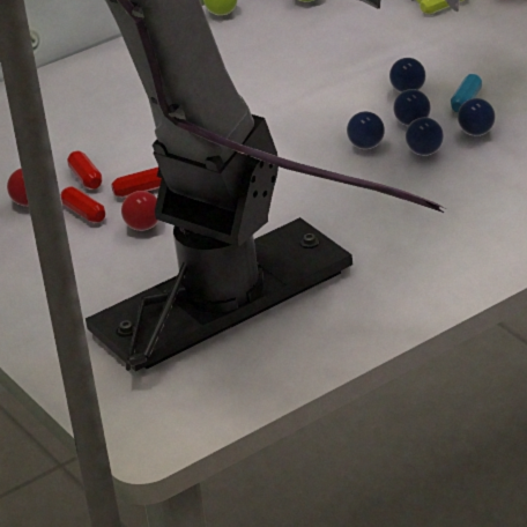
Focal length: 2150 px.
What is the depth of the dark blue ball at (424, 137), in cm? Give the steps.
True span ≈ 3.4 cm
Endpoints: (424, 117), (424, 156)
Span in pixels = 156 - 117 = 39 px
Distance = focal length · true span / span in pixels = 2150 · 3.4 / 39 = 187.4 cm
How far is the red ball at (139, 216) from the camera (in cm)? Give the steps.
True span ≈ 3.4 cm
Endpoints: (138, 190), (140, 231)
Span in pixels = √((140 - 138)² + (231 - 190)²) = 41 px
Distance = focal length · true span / span in pixels = 2150 · 3.4 / 41 = 178.3 cm
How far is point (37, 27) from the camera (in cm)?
206.3
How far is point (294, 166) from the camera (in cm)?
161.4
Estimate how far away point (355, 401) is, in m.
2.800
